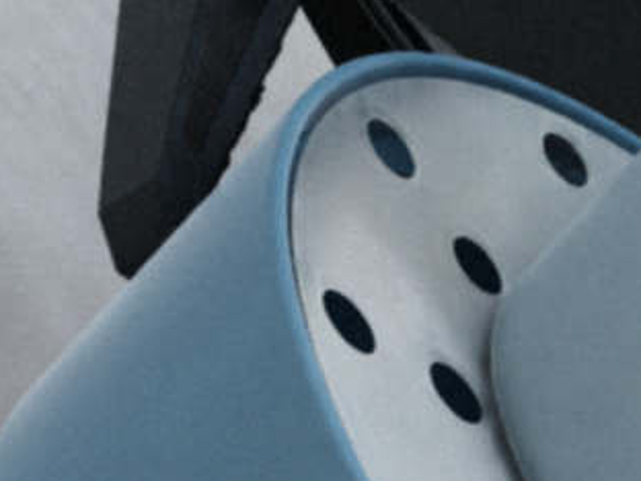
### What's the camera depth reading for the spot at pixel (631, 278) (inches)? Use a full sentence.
From where the picture was taken, the spot at pixel (631, 278) is about 9.3 inches away.

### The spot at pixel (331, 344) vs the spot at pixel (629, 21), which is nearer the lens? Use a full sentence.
In this photo, of the spot at pixel (331, 344) and the spot at pixel (629, 21), the one closer to the camera is the spot at pixel (331, 344).

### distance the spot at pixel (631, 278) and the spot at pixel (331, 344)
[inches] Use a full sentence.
The actual distance between the spot at pixel (631, 278) and the spot at pixel (331, 344) is close to 1.1 inches.

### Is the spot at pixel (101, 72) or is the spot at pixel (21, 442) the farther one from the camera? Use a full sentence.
Between the spot at pixel (21, 442) and the spot at pixel (101, 72), the one that lies farther from the camera is the spot at pixel (101, 72).

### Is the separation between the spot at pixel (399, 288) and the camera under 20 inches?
yep

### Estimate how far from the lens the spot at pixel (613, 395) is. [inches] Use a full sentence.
Relative to the camera, the spot at pixel (613, 395) sits at a depth of 9.3 inches.

